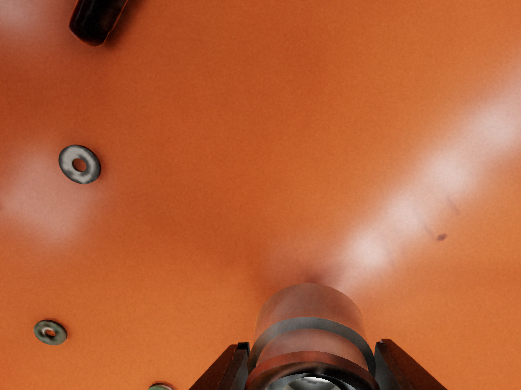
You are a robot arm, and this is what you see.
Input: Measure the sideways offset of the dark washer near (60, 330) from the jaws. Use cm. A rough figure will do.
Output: Left: 9 centimeters
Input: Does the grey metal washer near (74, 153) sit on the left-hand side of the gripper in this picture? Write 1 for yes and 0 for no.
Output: 1
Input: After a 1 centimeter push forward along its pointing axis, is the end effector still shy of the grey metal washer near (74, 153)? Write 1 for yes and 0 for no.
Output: 1
